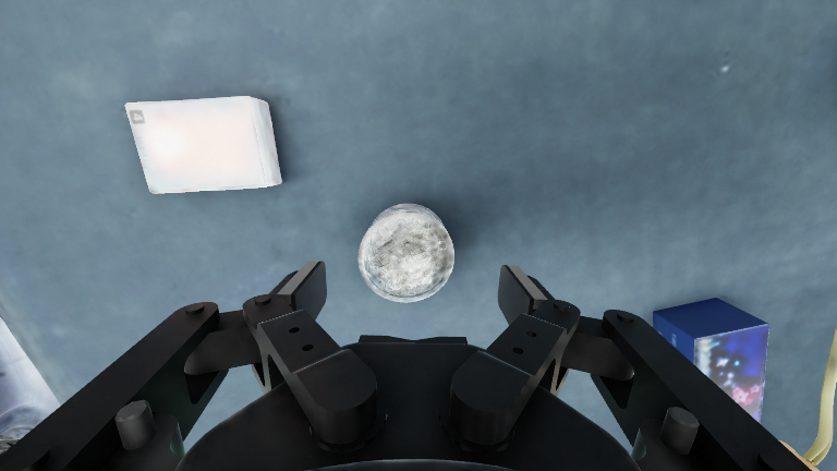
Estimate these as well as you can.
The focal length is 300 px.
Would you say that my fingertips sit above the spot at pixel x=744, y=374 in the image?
Yes.
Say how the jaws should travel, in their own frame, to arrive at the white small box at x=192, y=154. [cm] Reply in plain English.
13.2 centimetres left, 5.9 centimetres up and 4.6 centimetres forward in the hand's frame.
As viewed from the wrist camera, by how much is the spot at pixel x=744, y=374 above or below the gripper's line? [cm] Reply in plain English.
9.2 centimetres down in the tool frame.
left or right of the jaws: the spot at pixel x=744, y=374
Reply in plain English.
Right for the spot at pixel x=744, y=374.
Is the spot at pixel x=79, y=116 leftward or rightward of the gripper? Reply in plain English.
Left, I think.
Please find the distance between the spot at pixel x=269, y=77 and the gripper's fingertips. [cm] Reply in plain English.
15.6 centimetres, roughly.
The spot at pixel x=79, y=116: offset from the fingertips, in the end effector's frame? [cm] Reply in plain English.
Using the gripper's own axes, the move from the fingertips to the spot at pixel x=79, y=116 is 21.6 centimetres left, 8.3 centimetres up and 6.9 centimetres forward.
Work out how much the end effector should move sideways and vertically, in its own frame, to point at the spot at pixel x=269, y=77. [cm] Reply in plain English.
The in-plane displacement from the gripper axis to the spot at pixel x=269, y=77 amounts to 9.1 centimetres left and 10.5 centimetres up.
